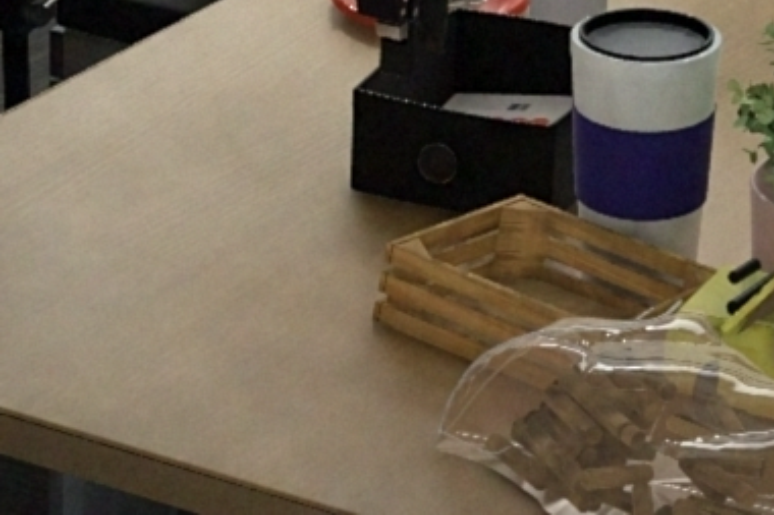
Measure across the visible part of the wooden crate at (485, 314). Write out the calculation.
Physical size ≈ 16.4 cm
Edges: (372, 308), (647, 242)
Apparent size = √((647 − 372)² + (308 − 242)²) = 283 px
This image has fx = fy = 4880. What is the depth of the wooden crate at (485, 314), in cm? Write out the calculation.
Depth = focal length × physical size ÷ apparent size = 4880 × 16.4 ÷ 283 = 282.8 cm
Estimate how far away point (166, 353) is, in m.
2.800
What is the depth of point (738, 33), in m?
3.326
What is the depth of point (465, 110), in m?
3.120
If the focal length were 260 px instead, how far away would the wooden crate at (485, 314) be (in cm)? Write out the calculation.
Depth = focal length × physical size ÷ apparent size = 260 × 16.4 ÷ 283 = 15.1 cm
